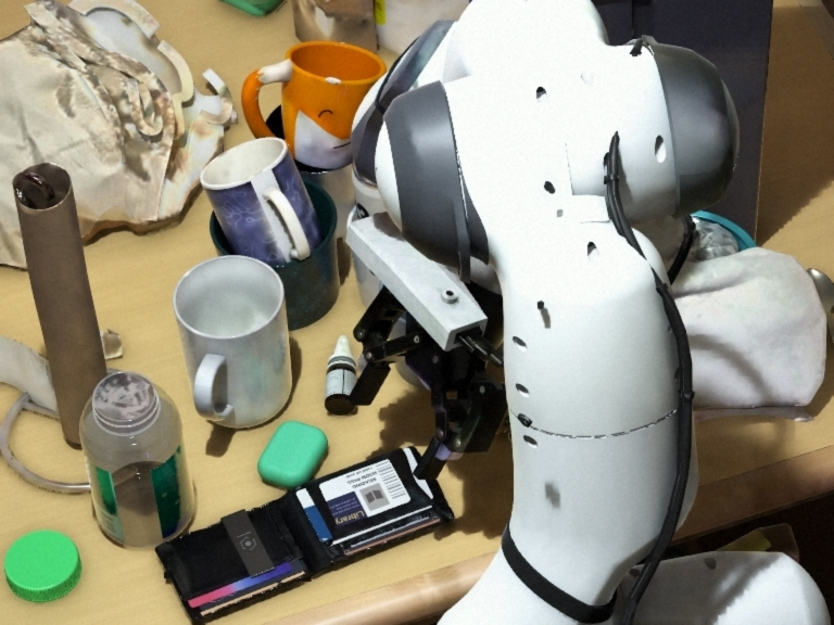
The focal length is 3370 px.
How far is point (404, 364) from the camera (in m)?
2.75
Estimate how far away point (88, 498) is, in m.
2.72
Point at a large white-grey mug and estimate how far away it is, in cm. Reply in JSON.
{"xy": [239, 314], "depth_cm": 276.2}
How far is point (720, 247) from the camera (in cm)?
271.9
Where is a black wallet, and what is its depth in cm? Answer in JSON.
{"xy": [265, 544], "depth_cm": 265.8}
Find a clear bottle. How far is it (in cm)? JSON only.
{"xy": [129, 413], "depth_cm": 256.9}
